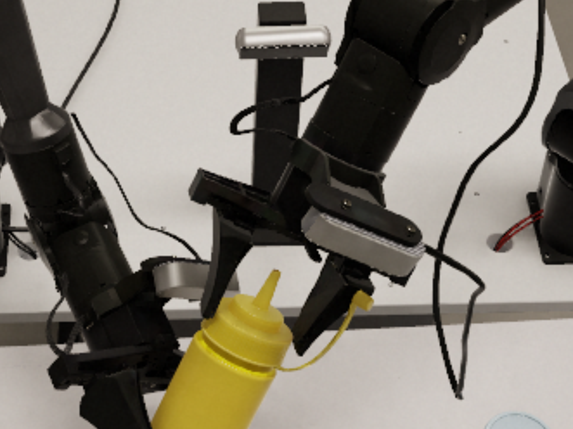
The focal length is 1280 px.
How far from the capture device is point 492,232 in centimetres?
127.7

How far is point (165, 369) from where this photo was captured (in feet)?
3.136

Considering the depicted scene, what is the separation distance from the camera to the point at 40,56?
1438 millimetres

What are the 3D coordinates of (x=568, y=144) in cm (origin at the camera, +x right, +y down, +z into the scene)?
(25.2, -6.2, 118.0)

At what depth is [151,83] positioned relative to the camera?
1.412 m

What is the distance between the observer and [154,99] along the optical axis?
139.4cm

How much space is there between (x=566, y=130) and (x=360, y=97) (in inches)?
16.54

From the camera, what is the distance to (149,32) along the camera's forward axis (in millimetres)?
1476

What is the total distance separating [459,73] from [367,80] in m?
0.654

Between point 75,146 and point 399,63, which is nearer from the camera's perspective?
point 399,63

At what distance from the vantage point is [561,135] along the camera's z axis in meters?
1.182

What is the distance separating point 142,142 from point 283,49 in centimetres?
31.9

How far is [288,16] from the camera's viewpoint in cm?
108.2

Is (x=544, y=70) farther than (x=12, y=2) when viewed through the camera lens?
Yes

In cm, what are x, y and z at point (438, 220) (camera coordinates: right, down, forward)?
(15.0, 0.6, 128.5)

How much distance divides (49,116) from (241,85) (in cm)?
48.0

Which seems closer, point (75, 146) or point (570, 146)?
point (75, 146)
